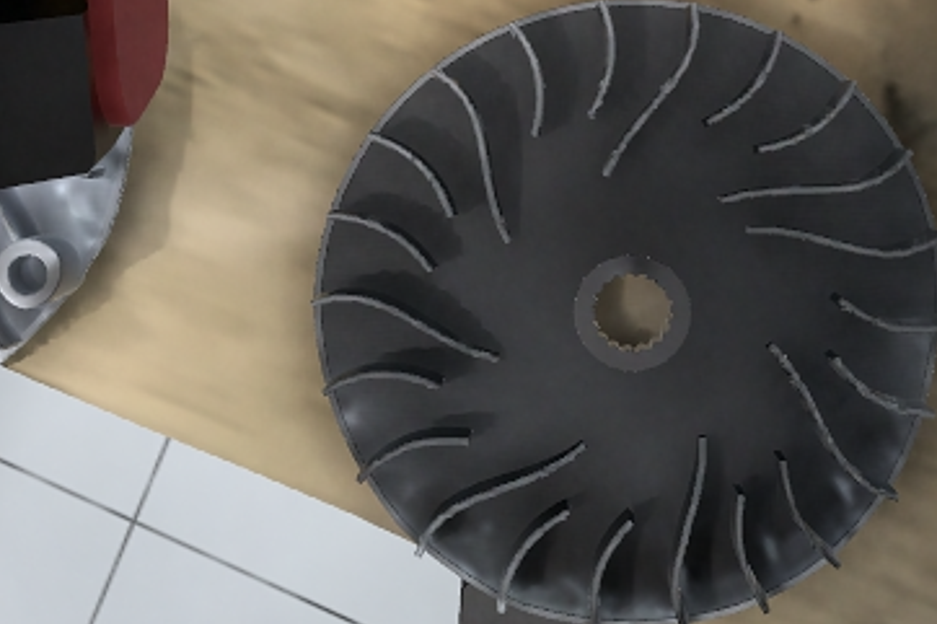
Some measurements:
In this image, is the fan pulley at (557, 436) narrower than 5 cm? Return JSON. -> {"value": false}
